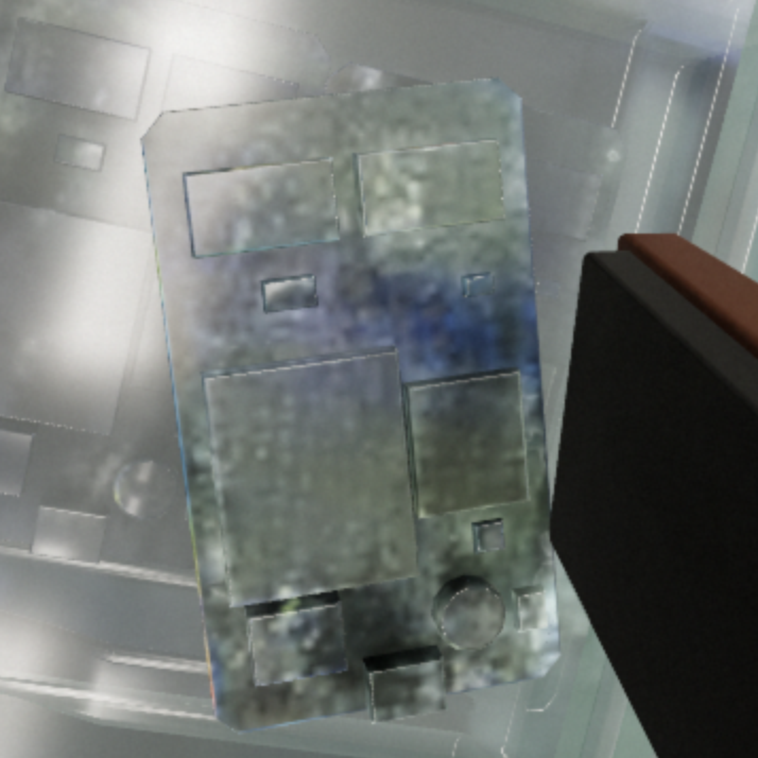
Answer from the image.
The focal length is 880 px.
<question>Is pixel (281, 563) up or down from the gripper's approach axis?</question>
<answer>Down</answer>
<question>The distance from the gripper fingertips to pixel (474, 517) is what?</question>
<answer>1.2 inches</answer>
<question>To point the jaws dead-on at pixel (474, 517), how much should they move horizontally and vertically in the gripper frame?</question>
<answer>Right: 0.8 inches and down: 0.8 inches</answer>
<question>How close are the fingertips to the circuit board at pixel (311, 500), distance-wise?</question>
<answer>0.7 inches</answer>
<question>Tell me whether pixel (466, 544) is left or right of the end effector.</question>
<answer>Right</answer>
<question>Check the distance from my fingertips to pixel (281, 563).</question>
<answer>0.9 inches</answer>
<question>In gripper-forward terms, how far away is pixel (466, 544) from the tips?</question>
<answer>0.5 inches</answer>
